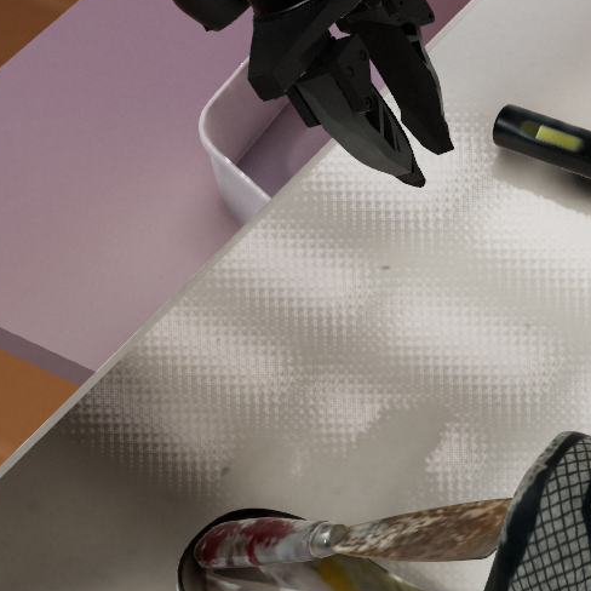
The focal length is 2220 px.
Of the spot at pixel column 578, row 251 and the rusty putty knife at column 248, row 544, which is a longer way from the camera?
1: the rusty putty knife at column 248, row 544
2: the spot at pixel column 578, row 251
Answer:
2
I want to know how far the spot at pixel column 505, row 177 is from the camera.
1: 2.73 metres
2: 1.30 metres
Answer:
2
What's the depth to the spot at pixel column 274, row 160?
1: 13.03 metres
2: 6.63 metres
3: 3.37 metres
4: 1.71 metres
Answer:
4
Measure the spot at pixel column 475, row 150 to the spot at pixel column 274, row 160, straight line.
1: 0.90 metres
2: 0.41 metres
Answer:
2
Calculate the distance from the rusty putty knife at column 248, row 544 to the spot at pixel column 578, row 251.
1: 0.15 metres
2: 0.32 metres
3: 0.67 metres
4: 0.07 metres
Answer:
2
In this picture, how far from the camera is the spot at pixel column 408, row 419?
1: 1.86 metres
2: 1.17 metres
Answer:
2
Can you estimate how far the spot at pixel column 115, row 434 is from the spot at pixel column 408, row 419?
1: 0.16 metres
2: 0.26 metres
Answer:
1
